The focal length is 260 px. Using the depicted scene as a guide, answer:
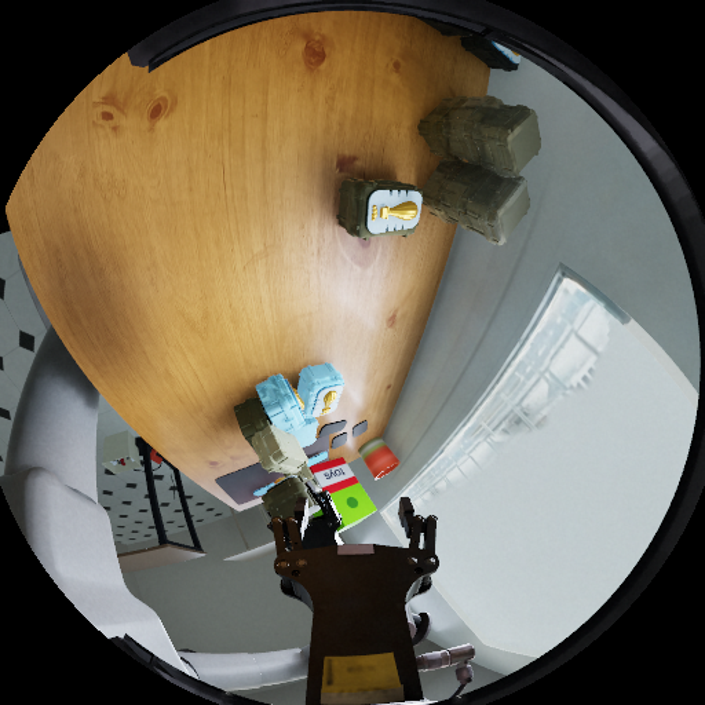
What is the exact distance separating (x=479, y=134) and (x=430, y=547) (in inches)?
14.47

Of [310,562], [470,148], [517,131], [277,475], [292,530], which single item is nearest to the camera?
[310,562]

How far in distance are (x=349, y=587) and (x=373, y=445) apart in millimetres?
811

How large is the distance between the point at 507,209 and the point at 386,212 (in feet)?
0.49

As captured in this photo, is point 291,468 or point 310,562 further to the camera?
point 291,468

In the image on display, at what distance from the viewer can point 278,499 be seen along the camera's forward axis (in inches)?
11.74

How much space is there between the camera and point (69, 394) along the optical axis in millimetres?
224

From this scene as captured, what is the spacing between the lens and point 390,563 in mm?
106

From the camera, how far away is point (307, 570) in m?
0.10

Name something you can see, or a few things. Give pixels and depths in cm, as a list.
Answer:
- small olive case (393, 204): 25.7 cm
- blue case (289, 417): 40.3 cm

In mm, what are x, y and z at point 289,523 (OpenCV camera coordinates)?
(-41, 113, 142)

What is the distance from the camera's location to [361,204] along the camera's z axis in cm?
24.5

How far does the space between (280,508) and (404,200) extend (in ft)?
1.36

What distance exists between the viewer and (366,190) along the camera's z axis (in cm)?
23.5

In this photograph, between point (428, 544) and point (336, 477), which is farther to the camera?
point (336, 477)

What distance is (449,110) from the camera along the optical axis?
0.21m

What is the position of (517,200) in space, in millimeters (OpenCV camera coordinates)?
(203, -188, 237)

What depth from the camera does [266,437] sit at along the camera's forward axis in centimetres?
37.6
